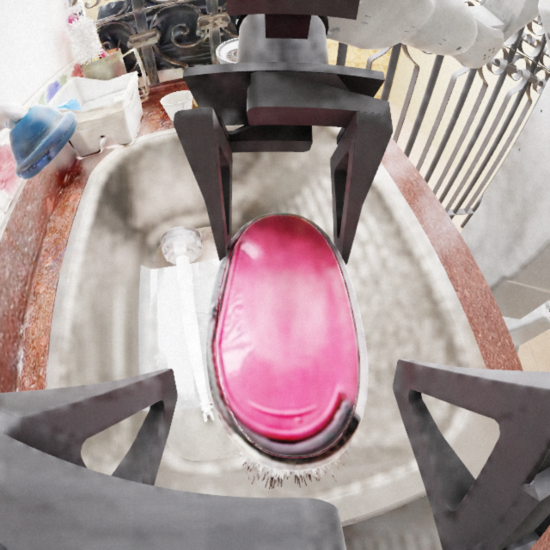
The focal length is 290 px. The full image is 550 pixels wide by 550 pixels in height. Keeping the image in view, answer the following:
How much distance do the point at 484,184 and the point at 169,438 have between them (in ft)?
5.284

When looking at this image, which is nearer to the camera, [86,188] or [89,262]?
[89,262]

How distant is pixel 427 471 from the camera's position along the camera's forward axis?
0.228 feet

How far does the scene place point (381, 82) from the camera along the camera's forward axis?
116 millimetres

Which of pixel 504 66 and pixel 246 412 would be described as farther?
pixel 504 66

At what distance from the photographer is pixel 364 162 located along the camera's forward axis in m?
0.125

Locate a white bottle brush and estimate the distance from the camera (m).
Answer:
(86, 42), 0.301 m

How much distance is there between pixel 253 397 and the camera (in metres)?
0.094

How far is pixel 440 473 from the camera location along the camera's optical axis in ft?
0.213

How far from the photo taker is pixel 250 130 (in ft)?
0.524

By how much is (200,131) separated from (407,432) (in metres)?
0.152

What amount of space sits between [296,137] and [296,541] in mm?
179

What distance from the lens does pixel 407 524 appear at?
22.1 cm

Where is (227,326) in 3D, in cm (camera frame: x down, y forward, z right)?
(2.1, 11.4, -1.9)

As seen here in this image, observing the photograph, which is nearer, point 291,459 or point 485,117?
point 291,459

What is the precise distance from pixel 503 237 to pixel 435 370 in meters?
0.411

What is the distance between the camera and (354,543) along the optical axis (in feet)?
0.822

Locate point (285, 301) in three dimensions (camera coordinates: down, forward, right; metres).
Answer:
(0.011, 0.118, 0.004)
